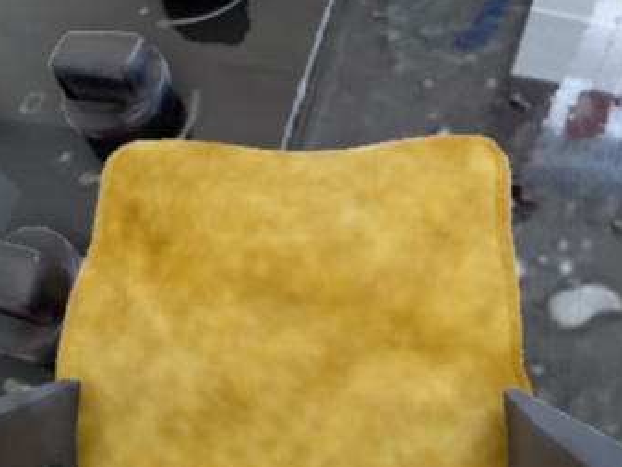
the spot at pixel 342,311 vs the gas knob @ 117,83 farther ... the gas knob @ 117,83
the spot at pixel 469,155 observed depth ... 8.5 cm
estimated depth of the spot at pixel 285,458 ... 6.8 cm
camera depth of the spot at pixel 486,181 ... 8.4 cm
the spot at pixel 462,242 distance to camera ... 8.0 cm
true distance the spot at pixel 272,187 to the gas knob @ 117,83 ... 8.8 cm
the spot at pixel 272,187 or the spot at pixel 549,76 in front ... the spot at pixel 272,187
